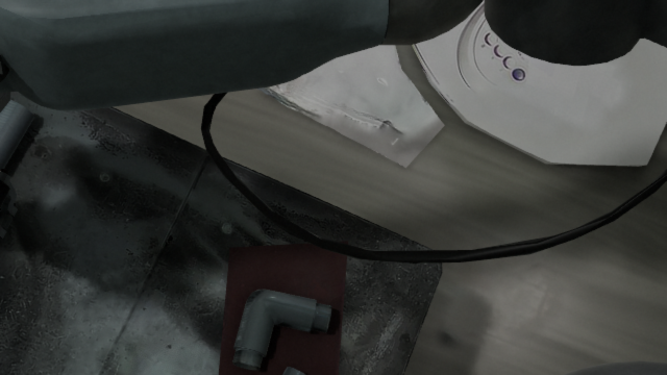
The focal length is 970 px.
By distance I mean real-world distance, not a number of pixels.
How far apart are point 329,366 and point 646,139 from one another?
1.955ft

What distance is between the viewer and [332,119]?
115.5 cm

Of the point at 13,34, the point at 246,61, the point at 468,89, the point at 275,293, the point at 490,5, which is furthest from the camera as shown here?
the point at 468,89

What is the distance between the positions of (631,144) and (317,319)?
1.894 ft

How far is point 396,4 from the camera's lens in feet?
1.502

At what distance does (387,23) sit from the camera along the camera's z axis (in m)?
0.464

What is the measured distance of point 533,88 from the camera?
45.58 inches

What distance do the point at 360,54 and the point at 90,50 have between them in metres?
0.782

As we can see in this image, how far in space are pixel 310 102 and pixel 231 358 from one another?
433 mm

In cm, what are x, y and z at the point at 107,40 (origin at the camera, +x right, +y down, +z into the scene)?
(-9.8, -6.4, 41.8)

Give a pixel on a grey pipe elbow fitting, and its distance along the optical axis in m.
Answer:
(280, 314), 0.784 m

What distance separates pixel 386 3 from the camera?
0.456 meters

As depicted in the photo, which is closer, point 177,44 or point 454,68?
point 177,44

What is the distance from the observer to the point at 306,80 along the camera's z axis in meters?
1.164

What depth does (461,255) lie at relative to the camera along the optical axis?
40.0cm

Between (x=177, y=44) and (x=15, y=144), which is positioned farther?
(x=15, y=144)

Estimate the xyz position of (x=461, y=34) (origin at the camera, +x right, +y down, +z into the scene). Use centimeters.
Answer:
(15.6, -18.6, 118.0)

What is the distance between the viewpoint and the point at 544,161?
118.5 centimetres
